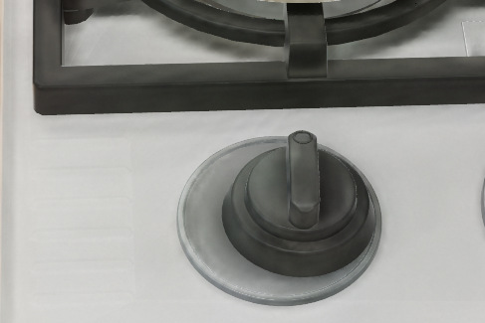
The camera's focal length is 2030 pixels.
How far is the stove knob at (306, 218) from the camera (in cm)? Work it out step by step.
Actual size ≈ 3.5 cm
Endpoints: (244, 166), (355, 259)
Size in pixels = √((355 - 244)² + (259 - 166)²) = 145 px
Distance = focal length × actual size / size in pixels = 2030 × 3.5 / 145 = 49.0 cm
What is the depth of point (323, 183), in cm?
47.9
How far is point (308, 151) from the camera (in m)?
0.474
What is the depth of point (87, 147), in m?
0.500
